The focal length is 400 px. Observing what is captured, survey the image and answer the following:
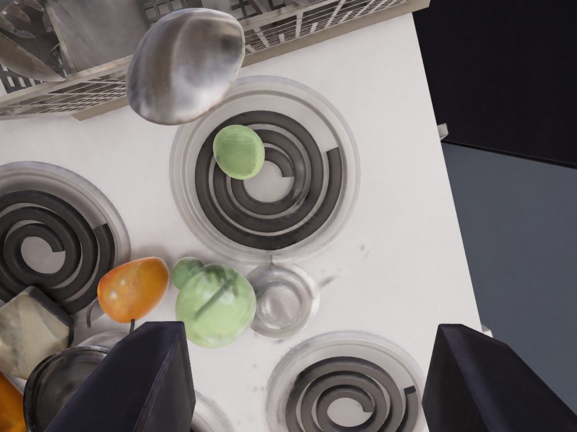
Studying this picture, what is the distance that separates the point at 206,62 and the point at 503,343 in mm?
95

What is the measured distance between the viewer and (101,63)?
17.5 cm

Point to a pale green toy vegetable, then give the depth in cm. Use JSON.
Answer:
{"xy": [206, 306], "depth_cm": 24.5}

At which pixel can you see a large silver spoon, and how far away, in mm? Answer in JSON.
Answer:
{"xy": [180, 86], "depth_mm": 104}

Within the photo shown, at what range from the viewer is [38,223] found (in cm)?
28.3

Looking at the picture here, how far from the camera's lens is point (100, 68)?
15.0 centimetres

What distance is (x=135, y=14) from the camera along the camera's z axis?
0.237 m

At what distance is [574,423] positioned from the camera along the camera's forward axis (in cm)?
6.2

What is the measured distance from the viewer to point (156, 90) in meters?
0.107

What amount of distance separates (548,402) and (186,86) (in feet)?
0.332

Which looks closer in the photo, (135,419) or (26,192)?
(135,419)

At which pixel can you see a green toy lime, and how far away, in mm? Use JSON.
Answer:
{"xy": [231, 148], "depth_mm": 229}

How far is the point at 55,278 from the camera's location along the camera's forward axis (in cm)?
28.5

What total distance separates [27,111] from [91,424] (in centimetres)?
19.6

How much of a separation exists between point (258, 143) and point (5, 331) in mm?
229

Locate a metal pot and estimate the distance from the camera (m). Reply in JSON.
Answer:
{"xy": [96, 343], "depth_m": 0.277}

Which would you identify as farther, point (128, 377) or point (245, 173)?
point (245, 173)

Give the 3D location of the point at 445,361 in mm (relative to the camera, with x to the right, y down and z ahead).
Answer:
(30, 28, 78)

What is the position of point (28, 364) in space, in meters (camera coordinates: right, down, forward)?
(-0.194, 0.111, 0.301)

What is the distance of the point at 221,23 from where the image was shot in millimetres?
118

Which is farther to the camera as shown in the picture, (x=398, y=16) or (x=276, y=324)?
(x=276, y=324)

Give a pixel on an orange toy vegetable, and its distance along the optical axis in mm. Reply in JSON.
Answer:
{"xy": [130, 296], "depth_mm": 247}
